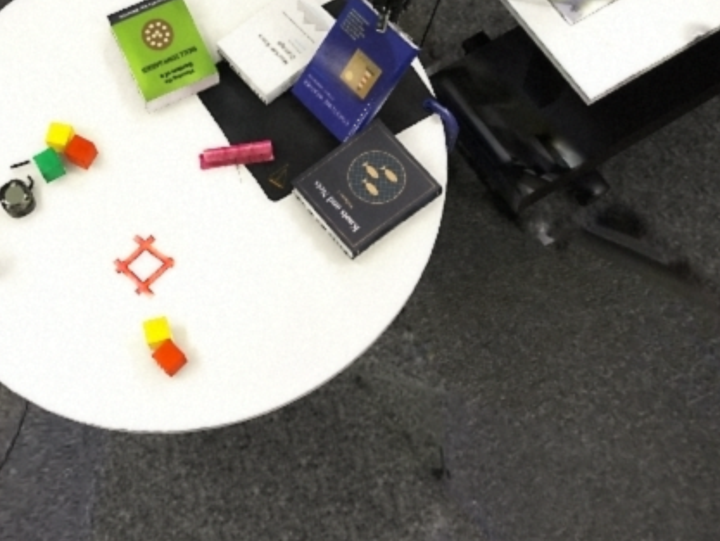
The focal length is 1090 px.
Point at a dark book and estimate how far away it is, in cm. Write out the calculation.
Pixel: (368, 190)
Edges: (319, 223), (411, 154)
Span in pixels = √((411 - 319)² + (223 - 154)²) = 115 px
Actual span ≈ 24.2 cm
Distance = focal length × actual span / span in pixels = 1090 × 24.2 / 115 = 229.4 cm
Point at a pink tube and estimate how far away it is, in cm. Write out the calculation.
Pixel: (230, 158)
Edges: (200, 160), (272, 150)
Span in pixels = √((272 - 200)² + (160 - 150)²) = 73 px
Actual span ≈ 15.7 cm
Distance = focal length × actual span / span in pixels = 1090 × 15.7 / 73 = 234.4 cm
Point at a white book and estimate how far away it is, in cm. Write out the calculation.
Pixel: (277, 61)
Edges: (240, 77), (320, 5)
Span in pixels = √((320 - 240)² + (77 - 5)²) = 108 px
Actual span ≈ 24.3 cm
Distance = focal length × actual span / span in pixels = 1090 × 24.3 / 108 = 245.2 cm
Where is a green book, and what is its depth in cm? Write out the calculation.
Pixel: (138, 33)
Edges: (127, 65), (199, 32)
Span in pixels = √((199 - 127)² + (65 - 32)²) = 79 px
Actual span ≈ 17.7 cm
Distance = focal length × actual span / span in pixels = 1090 × 17.7 / 79 = 244.2 cm
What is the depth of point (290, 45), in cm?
242.2
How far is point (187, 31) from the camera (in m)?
2.46
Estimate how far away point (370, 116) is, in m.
2.30
